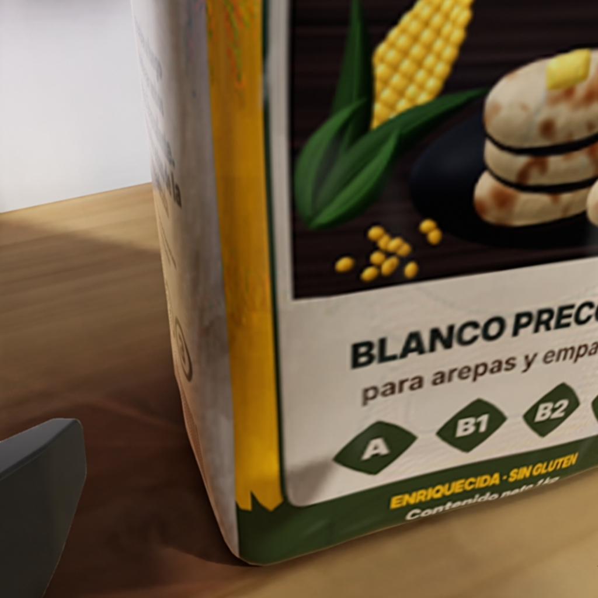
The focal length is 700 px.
If the gripper were to line up with the spot at pixel x=512, y=437, would it shift left or right? Tell me briefly.
Right, no doubt.
Estimate the vertical offset, in the gripper's frame, from the end-effector axis to the spot at pixel x=411, y=157. (Unit: inches) Tell me briefly.
Offset is 1.8 inches up.
Sideways distance, fingertips to the spot at pixel x=411, y=157 (inches)? Tell me briefly.
0.3 inches right.
Is the gripper currently to the right of the spot at pixel x=3, y=400, so that it must move left? (Y/N)
Y
Depth of the spot at pixel x=411, y=157 from the viewer (inches)? Tell me briefly.
It's 4.0 inches away.
how much further does the gripper need to advance to be level with the spot at pixel x=512, y=437
(Unit: inches) Tell me briefly.
Roughly 1.5 inches.
